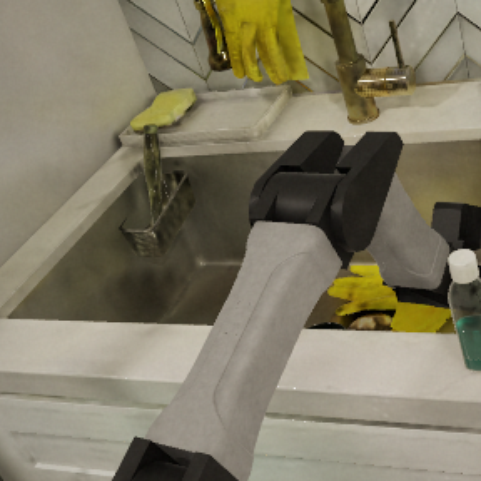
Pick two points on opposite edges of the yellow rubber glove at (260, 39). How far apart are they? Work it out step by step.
Real span ≈ 10.5 cm
Edge pixels: (227, 48), (297, 31)
Span in the image = √((297 - 227)² + (48 - 31)²) = 72 px
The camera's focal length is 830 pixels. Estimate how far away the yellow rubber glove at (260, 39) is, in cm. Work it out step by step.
Depth = focal length · real span / span in the image = 830 · 10.5 / 72 = 121.0 cm
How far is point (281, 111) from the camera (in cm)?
132.6
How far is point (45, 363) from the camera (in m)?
0.92
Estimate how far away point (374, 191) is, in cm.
69.5
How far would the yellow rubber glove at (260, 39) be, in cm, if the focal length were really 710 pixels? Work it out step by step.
Depth = focal length · real span / span in the image = 710 · 10.5 / 72 = 103.5 cm
